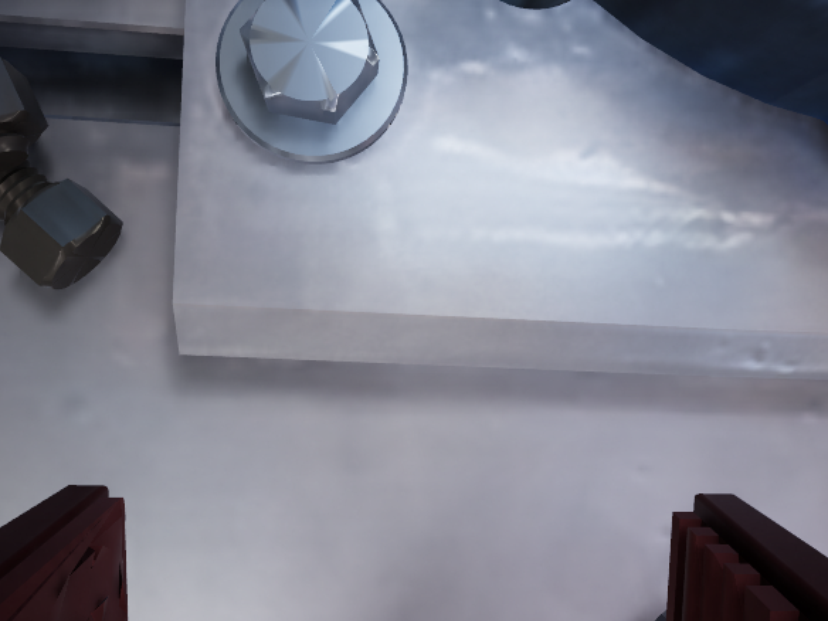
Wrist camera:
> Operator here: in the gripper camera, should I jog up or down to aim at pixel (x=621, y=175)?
up
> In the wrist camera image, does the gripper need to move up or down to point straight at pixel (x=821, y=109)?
up
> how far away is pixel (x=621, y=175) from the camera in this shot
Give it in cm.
13.9 cm
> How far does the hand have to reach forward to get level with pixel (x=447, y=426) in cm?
8.8 cm
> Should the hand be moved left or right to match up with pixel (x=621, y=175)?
right
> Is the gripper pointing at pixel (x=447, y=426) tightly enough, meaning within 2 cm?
yes
